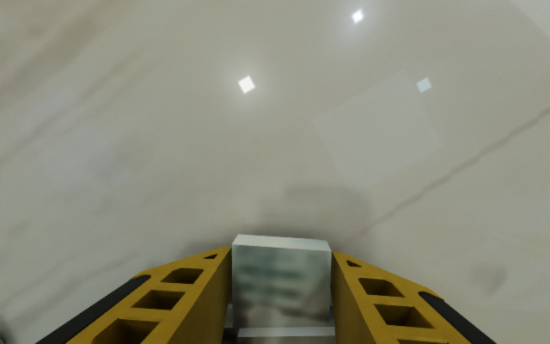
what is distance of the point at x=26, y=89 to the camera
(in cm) 9.3 cm
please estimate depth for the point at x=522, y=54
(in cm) 8.8 cm
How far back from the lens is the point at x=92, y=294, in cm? 10.1 cm
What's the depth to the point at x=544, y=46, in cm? 8.8 cm
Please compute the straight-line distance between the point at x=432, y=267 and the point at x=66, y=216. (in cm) 19.2 cm
